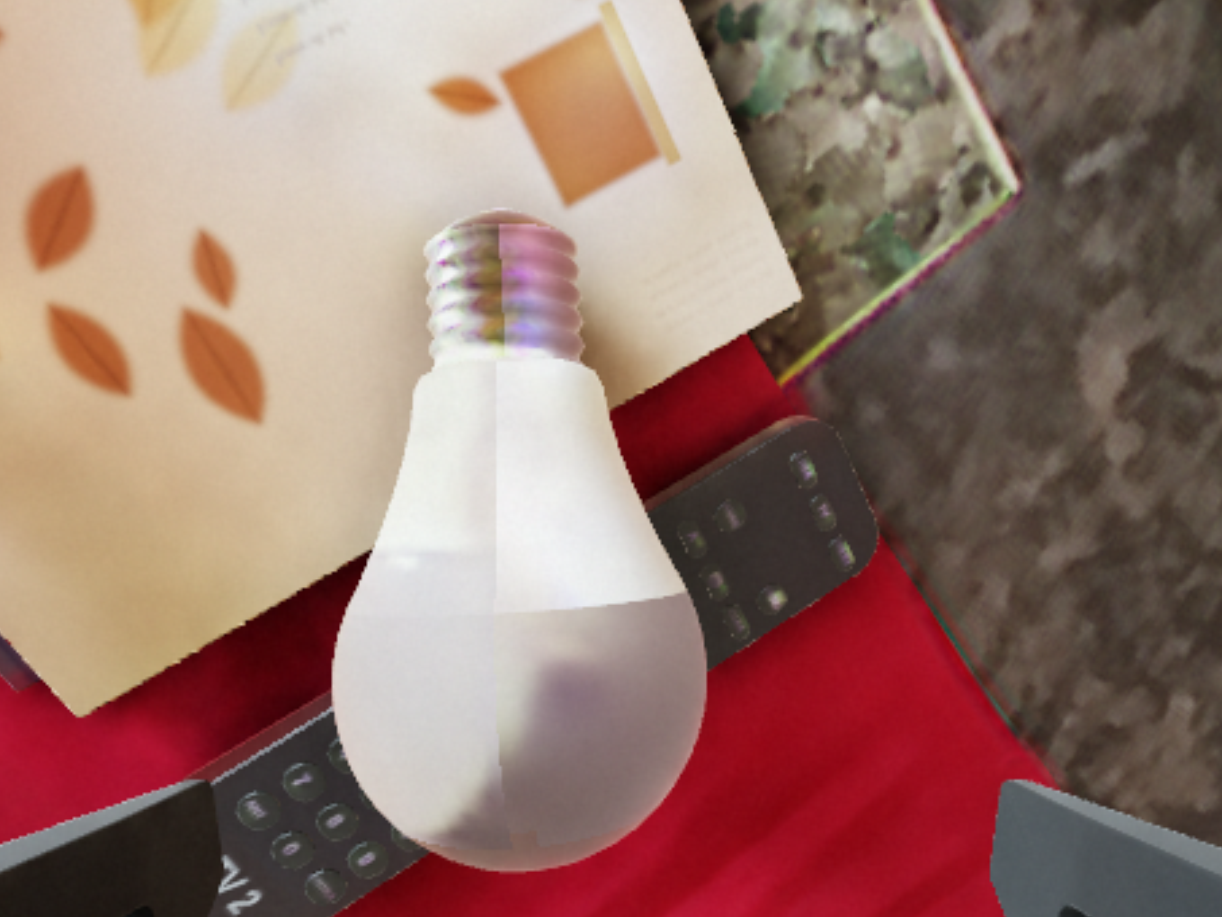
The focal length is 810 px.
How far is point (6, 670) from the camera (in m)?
0.152
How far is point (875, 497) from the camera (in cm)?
20.0
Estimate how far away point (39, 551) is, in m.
0.145
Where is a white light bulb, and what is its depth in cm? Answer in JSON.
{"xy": [497, 651], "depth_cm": 10.7}
